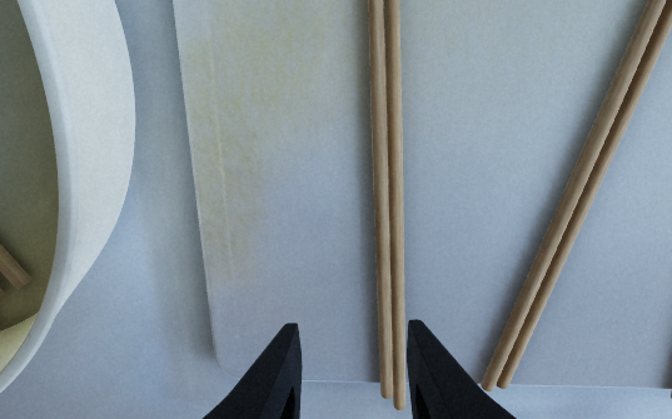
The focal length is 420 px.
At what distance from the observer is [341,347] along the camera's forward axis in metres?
0.22

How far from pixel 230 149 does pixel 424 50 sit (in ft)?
0.30

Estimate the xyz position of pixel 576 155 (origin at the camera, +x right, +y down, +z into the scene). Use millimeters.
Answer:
(106, -23, 185)

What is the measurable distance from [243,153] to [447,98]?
0.300 ft

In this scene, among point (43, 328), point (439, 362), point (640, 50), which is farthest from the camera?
point (640, 50)

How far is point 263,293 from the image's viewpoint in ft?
0.70

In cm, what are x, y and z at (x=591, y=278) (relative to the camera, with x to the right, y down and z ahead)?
(12.6, 3.4, 20.4)

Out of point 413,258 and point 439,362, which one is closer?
point 439,362

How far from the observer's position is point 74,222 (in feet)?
0.43

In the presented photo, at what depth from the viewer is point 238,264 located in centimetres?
20.8

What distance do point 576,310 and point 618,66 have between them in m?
0.12

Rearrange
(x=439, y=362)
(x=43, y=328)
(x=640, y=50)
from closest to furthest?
(x=439, y=362), (x=43, y=328), (x=640, y=50)

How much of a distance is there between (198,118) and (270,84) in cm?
3.5

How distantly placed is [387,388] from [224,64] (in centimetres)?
17.7

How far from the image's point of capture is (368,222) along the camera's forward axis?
199 millimetres

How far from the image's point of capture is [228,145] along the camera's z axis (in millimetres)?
190

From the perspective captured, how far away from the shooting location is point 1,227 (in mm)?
192

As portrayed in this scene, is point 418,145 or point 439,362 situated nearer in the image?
point 439,362

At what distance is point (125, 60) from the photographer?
6.78 inches

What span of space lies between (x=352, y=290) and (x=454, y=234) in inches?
2.26

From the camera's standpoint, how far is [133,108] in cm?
18.0

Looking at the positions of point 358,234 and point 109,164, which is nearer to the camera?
point 109,164

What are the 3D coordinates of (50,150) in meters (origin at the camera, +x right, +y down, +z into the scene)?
(-0.118, -0.024, 0.180)
